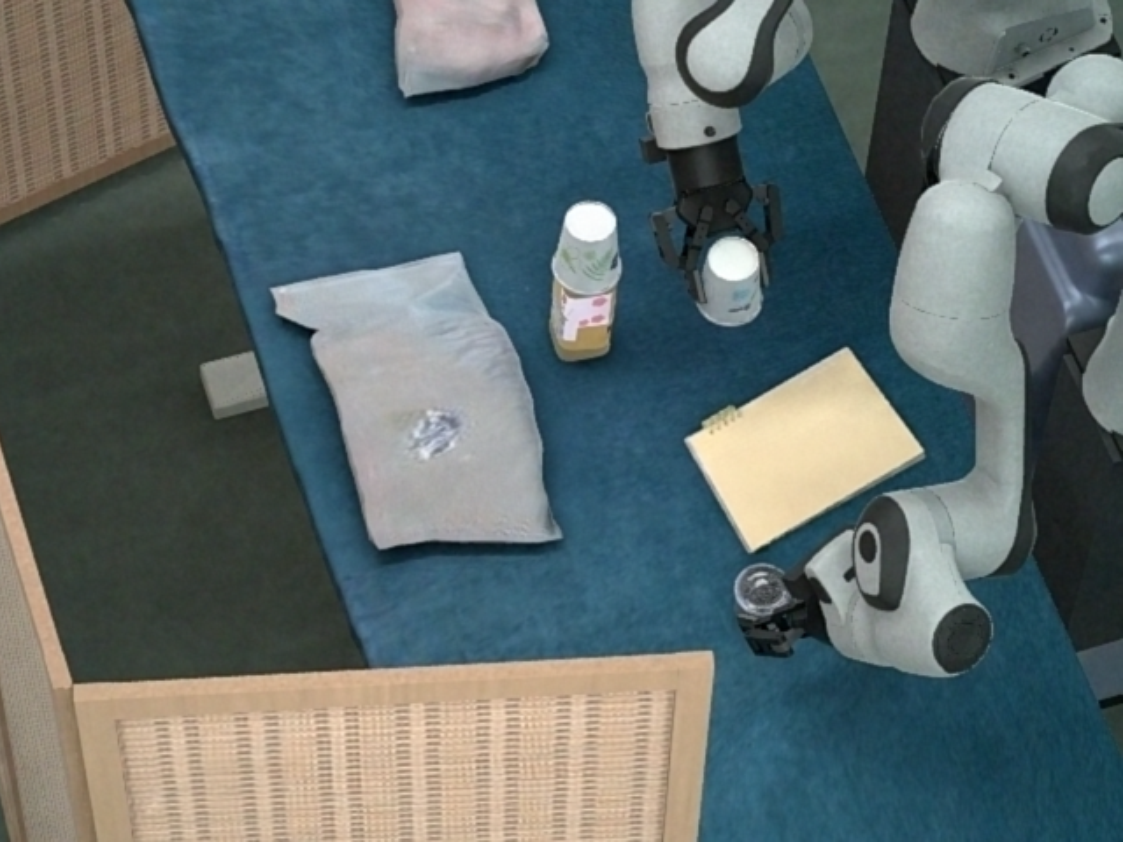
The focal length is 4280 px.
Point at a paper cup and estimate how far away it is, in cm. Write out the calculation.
Pixel: (583, 232)
Opposite edges: (586, 202), (586, 296)
Apparent size = 296 − 202 = 94 px
Actual size ≈ 10.1 cm
Distance from the camera = focal length × actual size ÷ apparent size = 4280 × 10.1 ÷ 94 = 459.9 cm
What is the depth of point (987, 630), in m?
4.085
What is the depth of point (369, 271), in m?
4.602
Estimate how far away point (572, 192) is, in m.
4.682
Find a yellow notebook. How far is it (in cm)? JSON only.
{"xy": [783, 474], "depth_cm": 448.9}
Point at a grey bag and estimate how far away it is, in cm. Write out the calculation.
Pixel: (423, 420)
Opposite edges: (344, 443), (521, 369)
Apparent size = √((521 − 344)² + (443 − 369)²) = 192 px
Actual size ≈ 20.3 cm
Distance from the camera = focal length × actual size ÷ apparent size = 4280 × 20.3 ÷ 192 = 452.5 cm
